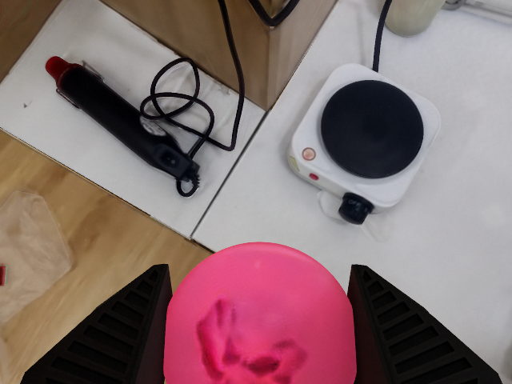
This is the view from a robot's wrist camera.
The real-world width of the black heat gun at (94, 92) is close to 1.6 inches.
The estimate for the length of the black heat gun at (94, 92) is 8.9 inches.
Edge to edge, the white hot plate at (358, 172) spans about 5.1 inches.
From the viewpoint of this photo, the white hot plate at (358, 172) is 16.8 inches away.
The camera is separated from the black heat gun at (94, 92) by 18.6 inches.
